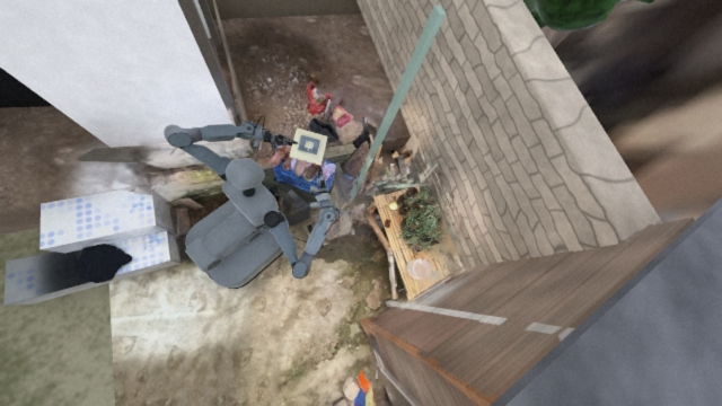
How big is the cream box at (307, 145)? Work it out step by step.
Physical span ≈ 16.9 cm
Edges: (297, 143), (324, 150)
Apparent span = √((324 - 297)² + (150 - 143)²) = 28 px
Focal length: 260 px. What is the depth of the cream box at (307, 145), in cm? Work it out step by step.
Distance = focal length × physical span / apparent span = 260 × 16.9 / 28 = 156.9 cm
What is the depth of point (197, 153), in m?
1.434
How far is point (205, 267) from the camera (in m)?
1.702
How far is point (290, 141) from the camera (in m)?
1.604
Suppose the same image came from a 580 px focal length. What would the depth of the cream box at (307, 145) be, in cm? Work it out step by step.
Distance = focal length × physical span / apparent span = 580 × 16.9 / 28 = 350.1 cm
